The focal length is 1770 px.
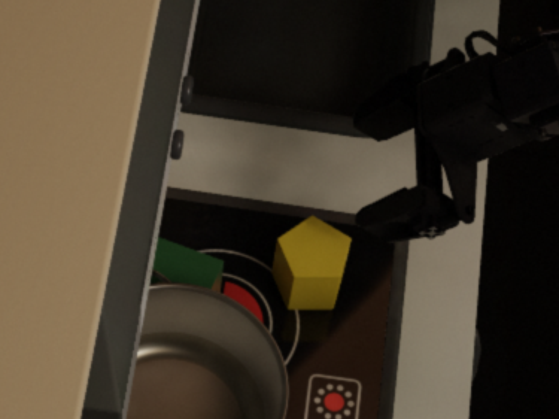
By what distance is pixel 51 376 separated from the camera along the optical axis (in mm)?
514

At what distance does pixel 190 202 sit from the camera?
1.008 m

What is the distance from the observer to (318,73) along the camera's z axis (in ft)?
3.732

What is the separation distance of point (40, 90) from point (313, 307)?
43.3 centimetres

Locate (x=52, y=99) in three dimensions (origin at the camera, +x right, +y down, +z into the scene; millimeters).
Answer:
(-72, -35, 563)

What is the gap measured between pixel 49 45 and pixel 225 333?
0.387 m

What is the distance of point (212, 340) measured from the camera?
0.950m

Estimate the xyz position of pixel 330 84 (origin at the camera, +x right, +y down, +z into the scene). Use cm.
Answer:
(3.2, -8.0, 113.4)

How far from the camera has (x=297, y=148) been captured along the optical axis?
1036mm

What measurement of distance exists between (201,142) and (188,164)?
0.017m

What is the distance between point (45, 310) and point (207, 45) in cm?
63.2

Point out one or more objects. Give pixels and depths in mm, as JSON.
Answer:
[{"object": "yellow block", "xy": [313, 269], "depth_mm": 948}]

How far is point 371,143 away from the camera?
1042 millimetres

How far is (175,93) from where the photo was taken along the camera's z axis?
0.707m

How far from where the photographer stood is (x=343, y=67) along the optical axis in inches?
44.95
